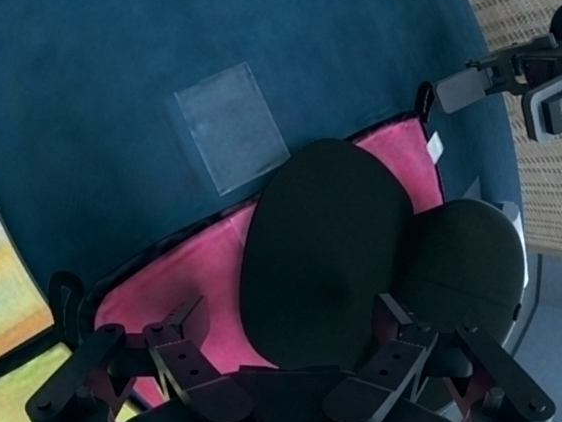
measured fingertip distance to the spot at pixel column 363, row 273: 0.054 metres.
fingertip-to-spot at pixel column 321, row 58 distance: 0.155 metres.
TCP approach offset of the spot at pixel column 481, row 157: 0.159 metres.
